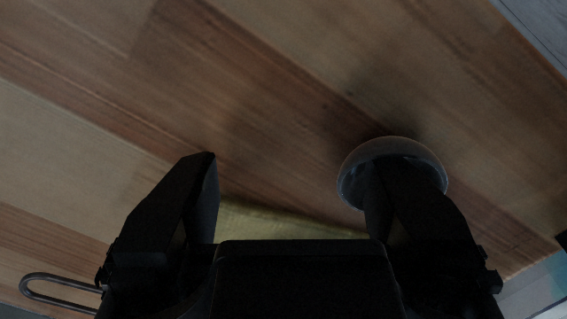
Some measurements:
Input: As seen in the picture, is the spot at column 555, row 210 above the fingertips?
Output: no
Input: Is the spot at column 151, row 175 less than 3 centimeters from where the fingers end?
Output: no
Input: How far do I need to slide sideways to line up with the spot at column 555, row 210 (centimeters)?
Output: right by 11.2 centimeters
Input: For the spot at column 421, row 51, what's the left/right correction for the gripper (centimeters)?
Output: right by 4.0 centimeters
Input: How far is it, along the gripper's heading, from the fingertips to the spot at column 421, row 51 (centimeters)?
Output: 1.1 centimeters
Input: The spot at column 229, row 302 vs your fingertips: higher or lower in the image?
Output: lower
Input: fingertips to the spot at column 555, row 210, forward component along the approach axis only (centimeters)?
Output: 1.1 centimeters
